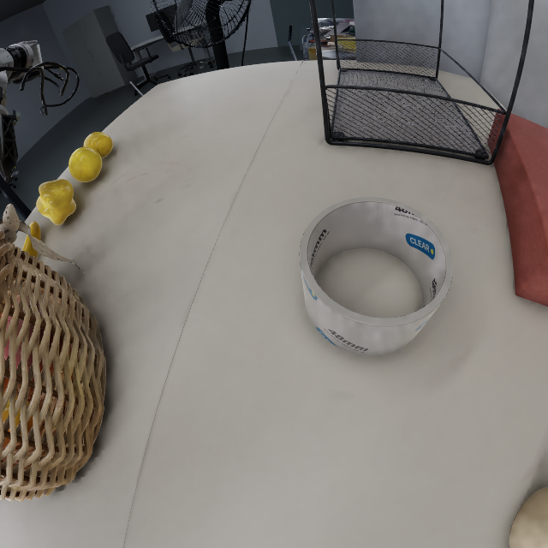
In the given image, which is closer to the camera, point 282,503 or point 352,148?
point 282,503

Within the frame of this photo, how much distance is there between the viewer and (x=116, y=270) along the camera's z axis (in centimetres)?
23.0

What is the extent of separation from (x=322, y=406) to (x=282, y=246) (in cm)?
12.0

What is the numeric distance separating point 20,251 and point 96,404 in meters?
0.12

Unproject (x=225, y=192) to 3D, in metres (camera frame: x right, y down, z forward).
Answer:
(-0.047, -0.079, 0.261)

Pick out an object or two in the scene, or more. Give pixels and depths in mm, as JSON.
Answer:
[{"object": "clear tape roll", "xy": [345, 330], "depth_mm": 137}, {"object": "black wire rack", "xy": [413, 114], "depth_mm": 224}, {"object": "wicker basket", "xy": [79, 396], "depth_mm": 133}, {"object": "yellow fruit", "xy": [50, 201], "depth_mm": 258}]

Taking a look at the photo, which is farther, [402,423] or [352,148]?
[352,148]

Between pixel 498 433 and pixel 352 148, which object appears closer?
pixel 498 433

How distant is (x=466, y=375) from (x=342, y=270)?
11.2cm

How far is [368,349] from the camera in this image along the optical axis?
5.85 inches

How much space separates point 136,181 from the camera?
0.31 m

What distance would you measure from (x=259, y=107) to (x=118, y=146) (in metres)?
0.25

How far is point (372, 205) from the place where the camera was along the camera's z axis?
0.539ft

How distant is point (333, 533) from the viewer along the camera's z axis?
0.338 feet

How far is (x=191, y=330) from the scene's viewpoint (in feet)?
0.61

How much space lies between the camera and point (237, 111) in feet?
1.21

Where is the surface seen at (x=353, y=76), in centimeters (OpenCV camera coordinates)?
(13.9, -34.7, 39.4)

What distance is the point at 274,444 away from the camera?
0.14 m
